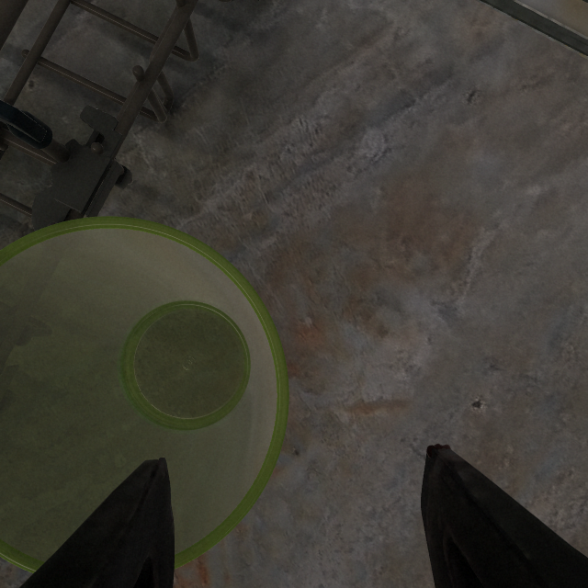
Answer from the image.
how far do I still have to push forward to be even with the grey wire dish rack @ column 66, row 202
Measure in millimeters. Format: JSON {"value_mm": 112}
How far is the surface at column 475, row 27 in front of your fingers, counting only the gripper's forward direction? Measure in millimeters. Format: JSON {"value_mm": 238}
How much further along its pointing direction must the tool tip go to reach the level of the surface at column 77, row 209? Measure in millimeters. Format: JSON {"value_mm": 111}
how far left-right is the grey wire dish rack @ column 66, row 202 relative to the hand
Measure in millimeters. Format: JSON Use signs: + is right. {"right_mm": -69}
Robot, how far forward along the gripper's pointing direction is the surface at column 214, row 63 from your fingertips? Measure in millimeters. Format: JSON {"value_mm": 228}
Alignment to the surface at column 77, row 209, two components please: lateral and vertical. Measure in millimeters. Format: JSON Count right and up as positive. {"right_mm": -66, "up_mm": 12}
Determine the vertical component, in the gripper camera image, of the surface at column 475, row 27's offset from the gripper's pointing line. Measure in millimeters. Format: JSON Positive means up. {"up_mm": 61}
